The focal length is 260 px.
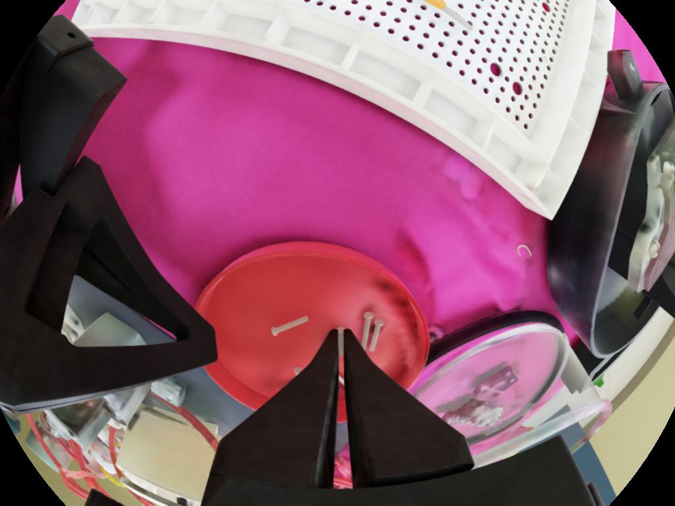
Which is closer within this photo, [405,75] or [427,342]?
[405,75]

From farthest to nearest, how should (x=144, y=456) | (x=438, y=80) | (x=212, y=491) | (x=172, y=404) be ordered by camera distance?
1. (x=172, y=404)
2. (x=144, y=456)
3. (x=438, y=80)
4. (x=212, y=491)

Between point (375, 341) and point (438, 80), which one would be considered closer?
point (438, 80)

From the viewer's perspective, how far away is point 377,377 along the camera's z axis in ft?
0.205

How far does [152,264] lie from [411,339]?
110 millimetres

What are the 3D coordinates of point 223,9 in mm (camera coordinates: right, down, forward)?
(-39, -82, 52)

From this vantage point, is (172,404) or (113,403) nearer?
(113,403)

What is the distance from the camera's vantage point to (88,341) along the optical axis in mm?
88

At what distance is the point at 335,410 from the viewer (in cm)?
8.4

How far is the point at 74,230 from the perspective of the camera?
0.040m

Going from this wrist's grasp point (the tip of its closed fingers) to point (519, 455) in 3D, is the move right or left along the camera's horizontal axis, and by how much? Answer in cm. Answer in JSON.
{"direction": "right", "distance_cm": 3.1}

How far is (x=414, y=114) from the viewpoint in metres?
0.064

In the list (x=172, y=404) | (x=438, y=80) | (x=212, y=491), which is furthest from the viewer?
(x=172, y=404)

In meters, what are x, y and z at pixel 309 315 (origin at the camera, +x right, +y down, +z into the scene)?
(-0.012, 0.026, 0.105)

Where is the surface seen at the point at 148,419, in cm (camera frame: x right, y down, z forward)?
(-13.3, 11.7, 11.8)

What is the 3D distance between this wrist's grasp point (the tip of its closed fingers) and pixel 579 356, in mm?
182

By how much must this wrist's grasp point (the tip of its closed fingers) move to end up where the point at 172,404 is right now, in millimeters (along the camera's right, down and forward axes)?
(-117, 67, 21)

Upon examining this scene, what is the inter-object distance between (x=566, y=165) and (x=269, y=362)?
16.0 centimetres

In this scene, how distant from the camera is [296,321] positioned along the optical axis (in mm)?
103

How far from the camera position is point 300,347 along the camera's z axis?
112 mm

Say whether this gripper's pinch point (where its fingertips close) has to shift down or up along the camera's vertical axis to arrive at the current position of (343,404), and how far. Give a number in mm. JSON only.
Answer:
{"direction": "down", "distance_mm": 50}

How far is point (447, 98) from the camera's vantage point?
0.231ft

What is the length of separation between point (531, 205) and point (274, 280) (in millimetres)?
105

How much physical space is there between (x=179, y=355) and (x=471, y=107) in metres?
0.123

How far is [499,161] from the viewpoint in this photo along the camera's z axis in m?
0.079
